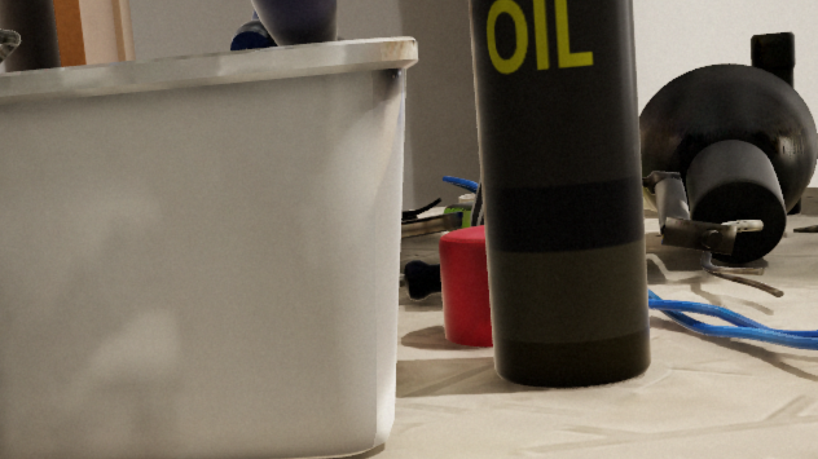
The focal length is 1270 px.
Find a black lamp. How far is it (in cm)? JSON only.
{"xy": [703, 146], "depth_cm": 65.9}
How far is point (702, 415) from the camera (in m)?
0.37
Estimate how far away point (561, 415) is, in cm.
38.5
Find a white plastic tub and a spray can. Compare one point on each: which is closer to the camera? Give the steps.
White plastic tub: at (272, 216), depth ≈ 33.8 cm
Spray can: at (589, 310), depth ≈ 40.9 cm
Depths: 33.8 < 40.9
Closer to the camera: white plastic tub
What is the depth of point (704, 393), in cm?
39.4
